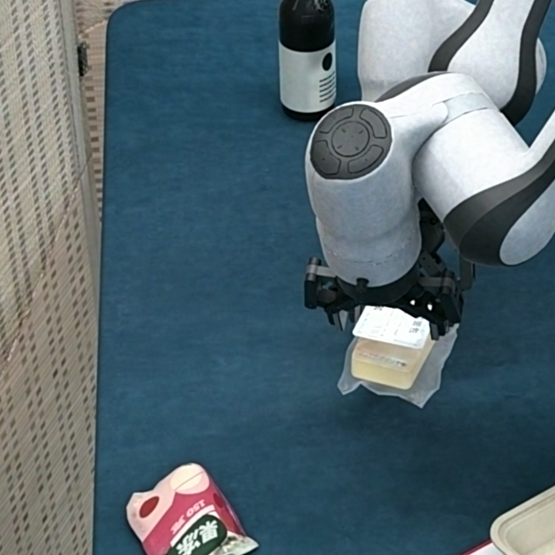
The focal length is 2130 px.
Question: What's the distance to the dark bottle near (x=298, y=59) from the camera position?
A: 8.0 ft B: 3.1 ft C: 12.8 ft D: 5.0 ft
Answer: A

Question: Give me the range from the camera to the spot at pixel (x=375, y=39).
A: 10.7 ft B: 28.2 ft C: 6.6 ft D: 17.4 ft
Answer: C

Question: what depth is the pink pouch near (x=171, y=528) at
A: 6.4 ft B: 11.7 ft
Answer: A

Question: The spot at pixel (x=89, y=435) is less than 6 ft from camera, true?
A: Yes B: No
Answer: B

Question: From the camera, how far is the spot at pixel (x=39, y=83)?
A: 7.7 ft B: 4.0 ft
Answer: A

